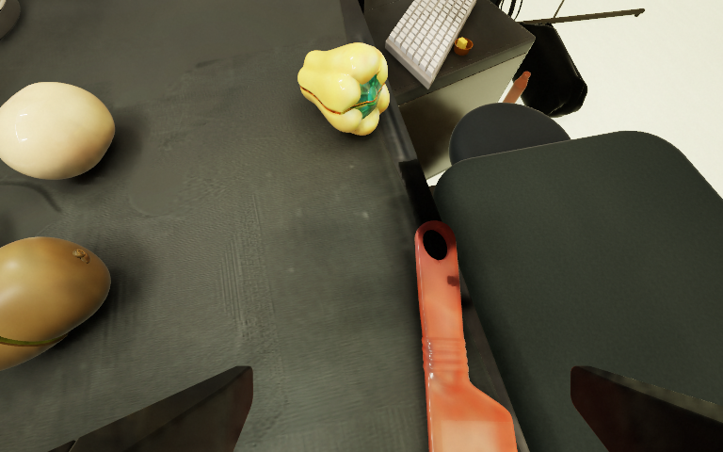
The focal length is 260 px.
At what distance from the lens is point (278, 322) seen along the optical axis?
0.14 meters

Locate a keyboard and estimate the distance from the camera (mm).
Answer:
(444, 20), 632 mm

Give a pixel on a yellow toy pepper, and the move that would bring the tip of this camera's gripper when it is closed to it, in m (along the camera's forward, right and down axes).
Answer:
(349,70), offset (0.074, -0.020, -0.130)

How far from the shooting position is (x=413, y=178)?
17.7 cm

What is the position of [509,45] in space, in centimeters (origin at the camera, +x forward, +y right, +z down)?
(63.4, 35.6, -43.3)

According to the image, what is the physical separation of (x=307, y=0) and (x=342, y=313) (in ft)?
0.95

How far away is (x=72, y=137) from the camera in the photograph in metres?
0.15

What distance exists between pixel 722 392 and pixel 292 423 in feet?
1.82

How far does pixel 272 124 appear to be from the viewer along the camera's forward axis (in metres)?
0.19

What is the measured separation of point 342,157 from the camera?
0.18 metres

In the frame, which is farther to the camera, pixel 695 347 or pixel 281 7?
pixel 695 347

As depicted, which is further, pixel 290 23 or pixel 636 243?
pixel 636 243

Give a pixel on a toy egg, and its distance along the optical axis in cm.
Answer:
(73, 132), 14.8 cm

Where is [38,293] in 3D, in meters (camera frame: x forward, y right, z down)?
(0.106, -0.130, 0.027)

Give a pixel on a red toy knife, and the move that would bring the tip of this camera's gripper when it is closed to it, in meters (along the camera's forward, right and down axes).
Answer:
(449,423), offset (0.047, 0.026, 0.045)

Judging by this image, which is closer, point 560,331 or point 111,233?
point 111,233

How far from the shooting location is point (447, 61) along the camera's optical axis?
60.6 cm

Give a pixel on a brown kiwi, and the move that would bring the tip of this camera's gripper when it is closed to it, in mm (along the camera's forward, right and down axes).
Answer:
(69, 280), offset (41, -139, -21)

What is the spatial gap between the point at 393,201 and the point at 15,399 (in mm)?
211

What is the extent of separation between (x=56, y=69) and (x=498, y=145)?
0.64 m

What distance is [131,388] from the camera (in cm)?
12.6

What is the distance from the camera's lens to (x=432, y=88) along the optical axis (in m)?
0.61
